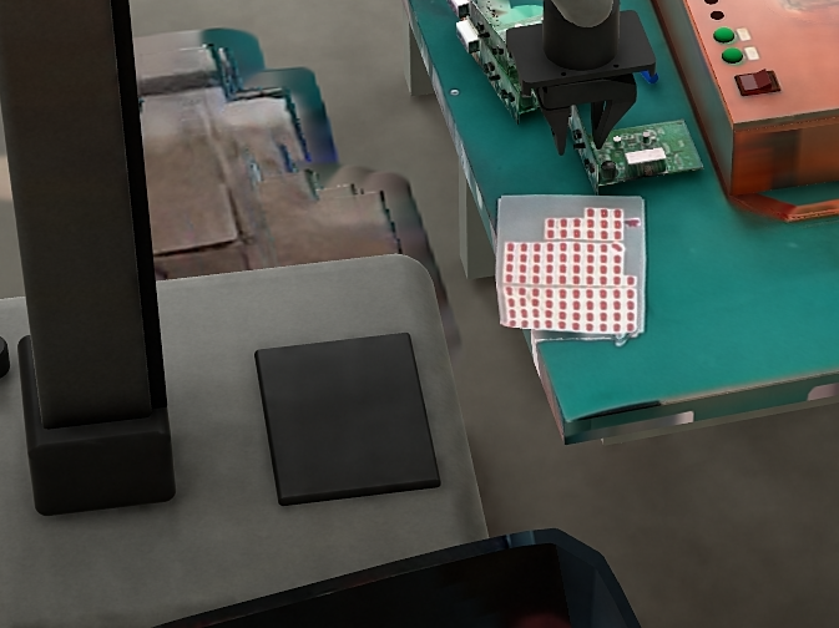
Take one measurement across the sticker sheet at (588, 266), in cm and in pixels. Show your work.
Actual size ~ 10.7 cm
Opposite edges: (496, 264), (639, 268)
Size in pixels = sqrt((639 - 496)**2 + (268 - 264)**2) = 143 px
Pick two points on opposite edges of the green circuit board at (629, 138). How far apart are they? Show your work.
Actual size ~ 8.7 cm
Opposite edges: (578, 151), (686, 124)
Size in pixels = sqrt((686 - 578)**2 + (151 - 124)**2) = 111 px
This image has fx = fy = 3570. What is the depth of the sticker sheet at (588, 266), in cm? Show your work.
Depth = focal length * actual size / size in pixels = 3570 * 10.7 / 143 = 267.1 cm
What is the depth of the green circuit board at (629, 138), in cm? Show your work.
Depth = focal length * actual size / size in pixels = 3570 * 8.7 / 111 = 279.8 cm
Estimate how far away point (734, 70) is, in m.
2.710
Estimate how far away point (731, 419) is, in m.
2.620
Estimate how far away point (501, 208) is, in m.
2.712
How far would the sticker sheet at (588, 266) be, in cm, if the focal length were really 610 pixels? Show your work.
Depth = focal length * actual size / size in pixels = 610 * 10.7 / 143 = 45.6 cm
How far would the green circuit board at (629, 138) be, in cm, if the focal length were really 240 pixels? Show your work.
Depth = focal length * actual size / size in pixels = 240 * 8.7 / 111 = 18.8 cm
